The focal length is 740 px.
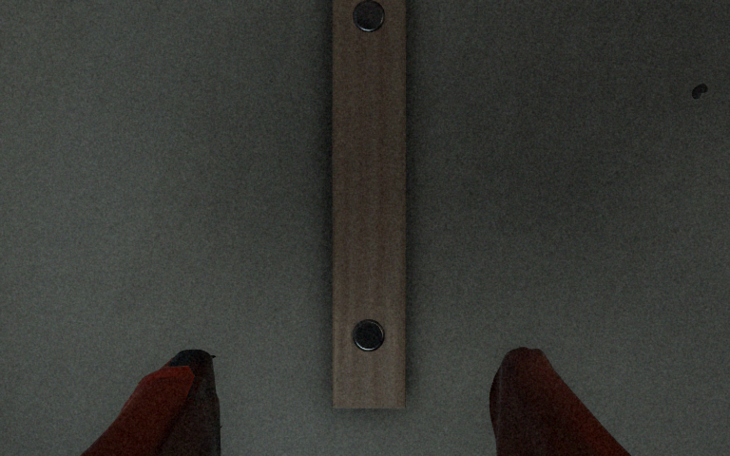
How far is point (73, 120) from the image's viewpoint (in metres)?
0.178

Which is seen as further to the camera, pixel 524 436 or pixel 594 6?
pixel 594 6

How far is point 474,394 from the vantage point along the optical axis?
0.177 meters

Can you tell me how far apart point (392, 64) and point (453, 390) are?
78 mm

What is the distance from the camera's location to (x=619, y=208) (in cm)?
17.7

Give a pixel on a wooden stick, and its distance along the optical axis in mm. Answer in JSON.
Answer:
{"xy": [378, 221], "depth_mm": 171}

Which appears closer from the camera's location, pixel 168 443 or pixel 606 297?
pixel 168 443

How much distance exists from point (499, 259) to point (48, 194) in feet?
0.358

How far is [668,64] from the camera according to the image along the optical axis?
17.7 cm

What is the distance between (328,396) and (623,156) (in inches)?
3.57

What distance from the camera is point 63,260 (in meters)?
0.178

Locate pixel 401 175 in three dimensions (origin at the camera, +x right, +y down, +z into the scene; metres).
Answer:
(0.008, -0.012, 0.171)

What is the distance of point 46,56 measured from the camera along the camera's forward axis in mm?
178

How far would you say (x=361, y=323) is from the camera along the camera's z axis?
0.170m

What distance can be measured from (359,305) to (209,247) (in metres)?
0.039

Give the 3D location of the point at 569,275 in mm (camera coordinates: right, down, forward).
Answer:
(49, 11, 177)

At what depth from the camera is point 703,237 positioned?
0.176 m
